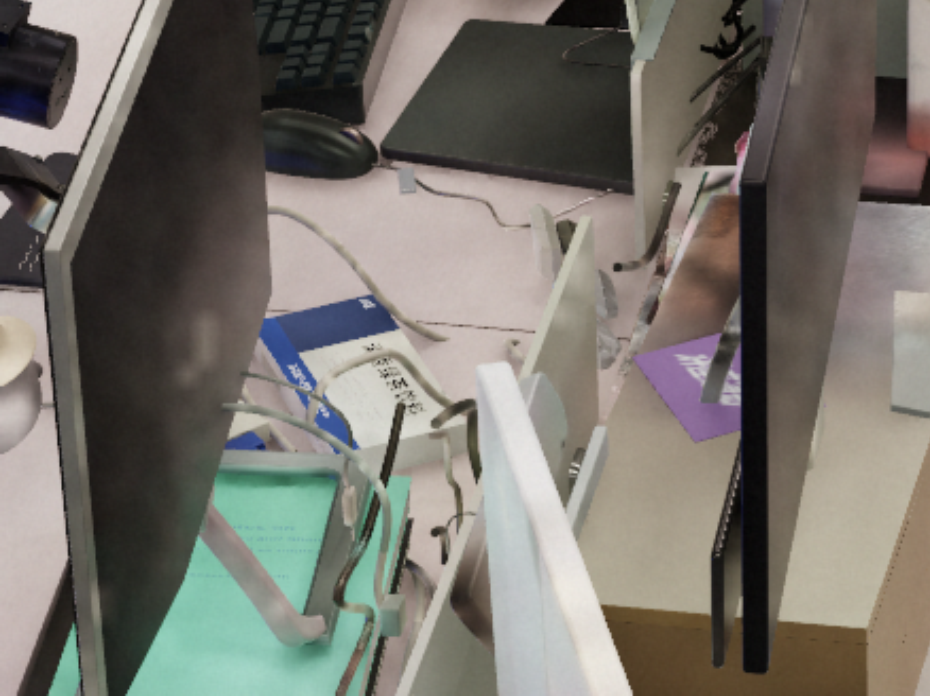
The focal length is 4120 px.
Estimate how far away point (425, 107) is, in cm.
310.1
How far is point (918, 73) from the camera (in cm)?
300.8
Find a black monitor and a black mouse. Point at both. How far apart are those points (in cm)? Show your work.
Black monitor: pixel (158, 168), depth ≈ 218.0 cm
Black mouse: pixel (291, 149), depth ≈ 302.0 cm
Difference in the image plane ≈ 4.0 cm
Depth difference = 302.0 - 218.0 = 84.0 cm
Total distance = sqrt(difference in the image plane^2 + depth difference^2) = sqrt(4.0^2 + 84.0^2) = 84.1 cm
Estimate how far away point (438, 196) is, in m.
3.00
